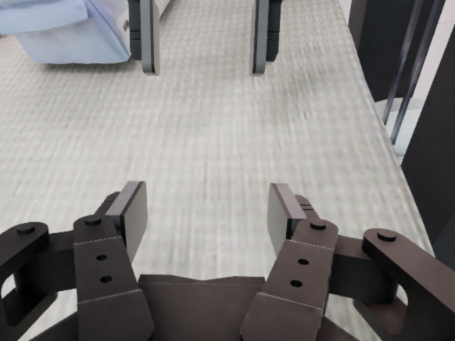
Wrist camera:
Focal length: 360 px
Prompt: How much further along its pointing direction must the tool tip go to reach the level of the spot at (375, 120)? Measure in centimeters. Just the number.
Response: 9.7

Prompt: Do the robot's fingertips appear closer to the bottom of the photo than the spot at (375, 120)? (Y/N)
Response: Y

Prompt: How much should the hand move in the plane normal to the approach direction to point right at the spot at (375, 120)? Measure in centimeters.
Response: right: 10.9 / up: 1.9

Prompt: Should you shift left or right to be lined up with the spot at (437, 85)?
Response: right

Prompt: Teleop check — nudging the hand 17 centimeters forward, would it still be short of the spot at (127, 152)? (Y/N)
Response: N

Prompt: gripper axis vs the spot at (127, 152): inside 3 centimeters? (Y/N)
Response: N

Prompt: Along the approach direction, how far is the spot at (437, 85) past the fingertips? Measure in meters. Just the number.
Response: 0.270

